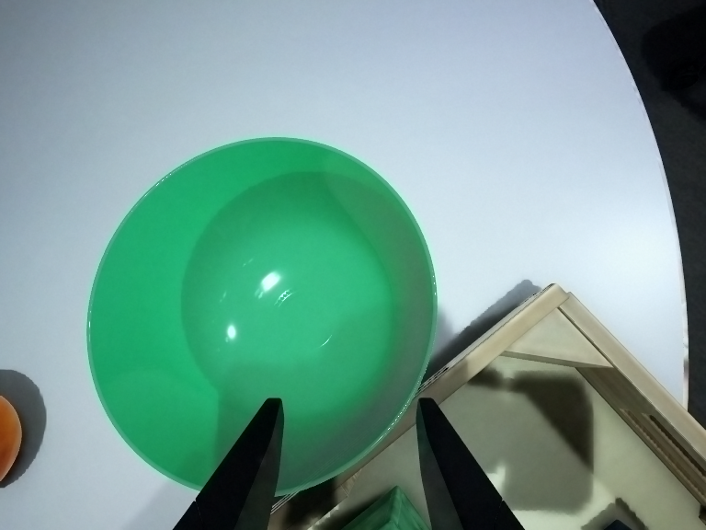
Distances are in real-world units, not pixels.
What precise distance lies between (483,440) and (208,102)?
29.0 cm

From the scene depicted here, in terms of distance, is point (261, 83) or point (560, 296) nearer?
point (560, 296)

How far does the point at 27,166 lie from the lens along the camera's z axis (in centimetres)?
31.6

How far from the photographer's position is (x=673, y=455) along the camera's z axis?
188 mm

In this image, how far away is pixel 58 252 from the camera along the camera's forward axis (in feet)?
0.963

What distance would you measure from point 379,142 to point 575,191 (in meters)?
0.127

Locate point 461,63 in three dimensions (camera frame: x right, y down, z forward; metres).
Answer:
(0.075, -0.138, 0.281)

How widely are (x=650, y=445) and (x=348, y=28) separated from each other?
318mm

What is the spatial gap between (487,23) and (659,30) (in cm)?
114.8

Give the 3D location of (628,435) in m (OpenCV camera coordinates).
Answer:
(0.141, 0.087, 0.211)

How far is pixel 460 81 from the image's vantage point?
0.278m

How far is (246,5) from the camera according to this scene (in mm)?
321

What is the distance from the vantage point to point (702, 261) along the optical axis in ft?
3.033

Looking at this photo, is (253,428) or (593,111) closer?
(253,428)

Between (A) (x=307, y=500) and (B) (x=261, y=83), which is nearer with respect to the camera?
(A) (x=307, y=500)

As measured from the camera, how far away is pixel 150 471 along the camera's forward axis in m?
0.248

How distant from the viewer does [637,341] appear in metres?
0.225
